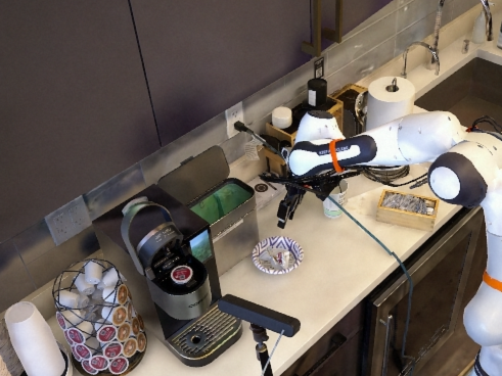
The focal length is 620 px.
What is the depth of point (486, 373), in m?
1.435
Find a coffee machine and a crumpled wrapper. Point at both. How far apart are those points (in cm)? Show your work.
Coffee machine: at (155, 221), depth ≈ 154.2 cm
Crumpled wrapper: at (282, 264), depth ≈ 181.7 cm
Gap in the image plane ≈ 34.8 cm
Depth gap = 181.7 - 154.2 = 27.5 cm
Straight-line distance = √(gap in the image plane² + depth gap²) = √(34.8² + 27.5²) = 44.4 cm
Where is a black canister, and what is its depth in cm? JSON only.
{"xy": [320, 99], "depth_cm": 205.5}
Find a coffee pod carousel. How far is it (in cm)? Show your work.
Location: (117, 339)
Edges: (64, 331), (133, 307)
Apparent size = √((133 - 64)² + (331 - 307)²) = 73 px
True size ≈ 17.9 cm
Depth = focal length × true size / apparent size = 620 × 17.9 / 73 = 152.0 cm
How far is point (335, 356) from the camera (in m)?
1.867
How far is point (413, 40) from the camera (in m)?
2.513
